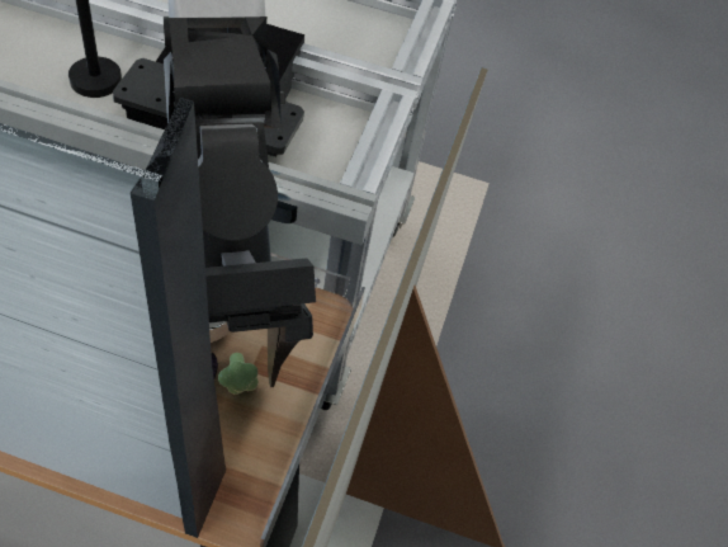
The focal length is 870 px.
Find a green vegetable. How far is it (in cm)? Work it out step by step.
Pixel: (236, 383)
Endpoints: (227, 389), (251, 363)
Size in pixels = √((251 − 227)² + (389 − 363)²) = 35 px
Actual size ≈ 2.9 cm
Distance = focal length × actual size / size in pixels = 870 × 2.9 / 35 = 72.1 cm
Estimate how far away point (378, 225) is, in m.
1.295
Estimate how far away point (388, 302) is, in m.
1.452
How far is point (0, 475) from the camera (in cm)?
70.6
